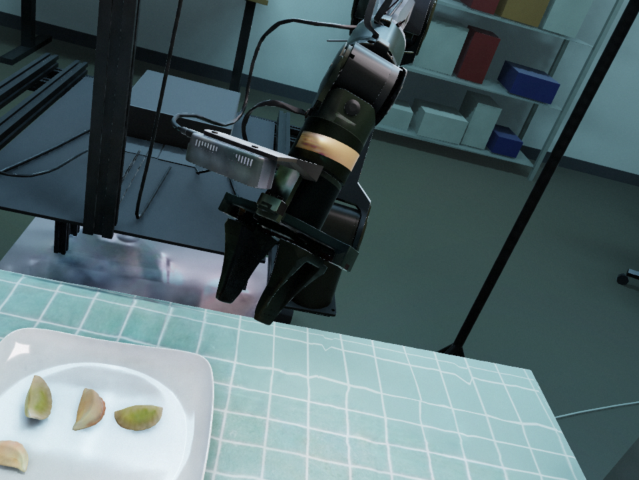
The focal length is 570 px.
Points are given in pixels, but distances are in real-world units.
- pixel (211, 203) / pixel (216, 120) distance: 10 inches
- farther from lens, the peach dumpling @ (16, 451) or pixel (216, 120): pixel (216, 120)
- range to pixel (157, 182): 42 inches
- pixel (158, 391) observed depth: 24 inches
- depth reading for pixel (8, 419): 21 inches
